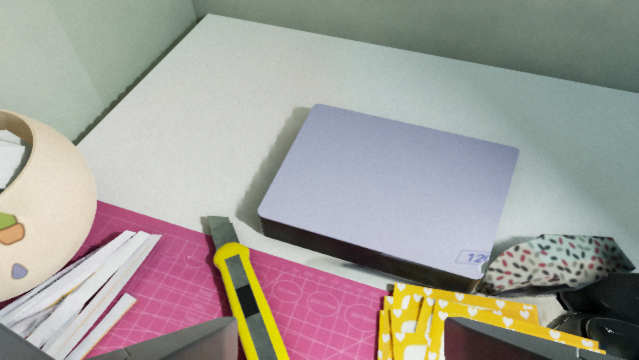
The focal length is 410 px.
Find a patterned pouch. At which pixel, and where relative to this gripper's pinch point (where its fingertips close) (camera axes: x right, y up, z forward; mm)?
[551, 257], offset (152, -12, 175)

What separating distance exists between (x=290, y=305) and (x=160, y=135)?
0.222 meters

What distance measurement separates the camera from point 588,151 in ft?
1.266

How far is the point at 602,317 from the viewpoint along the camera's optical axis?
0.272 m

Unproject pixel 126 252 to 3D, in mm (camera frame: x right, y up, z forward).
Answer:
(-145, -54, 307)

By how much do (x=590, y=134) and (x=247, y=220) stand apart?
13.44 inches

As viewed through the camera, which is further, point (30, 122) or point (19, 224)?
point (30, 122)

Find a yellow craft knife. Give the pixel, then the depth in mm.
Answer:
(256, 325), 267 mm

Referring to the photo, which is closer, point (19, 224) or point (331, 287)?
point (19, 224)

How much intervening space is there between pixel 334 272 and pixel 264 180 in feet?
0.357

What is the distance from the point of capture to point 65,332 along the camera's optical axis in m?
0.271

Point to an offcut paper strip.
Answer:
(29, 313)

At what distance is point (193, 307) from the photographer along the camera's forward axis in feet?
0.948

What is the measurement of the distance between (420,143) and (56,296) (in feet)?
0.987

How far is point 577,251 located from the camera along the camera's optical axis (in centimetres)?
28.8

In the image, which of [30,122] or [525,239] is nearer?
[30,122]

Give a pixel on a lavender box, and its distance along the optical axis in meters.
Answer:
(433,277), 0.289 meters

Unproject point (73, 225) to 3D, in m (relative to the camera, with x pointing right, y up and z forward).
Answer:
(-0.165, -0.030, 0.273)

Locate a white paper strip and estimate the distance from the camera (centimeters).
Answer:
(50, 290), 28.2 centimeters

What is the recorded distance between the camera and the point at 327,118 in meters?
0.372

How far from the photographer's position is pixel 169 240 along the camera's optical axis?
0.324 m

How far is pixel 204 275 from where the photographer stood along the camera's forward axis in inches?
11.99
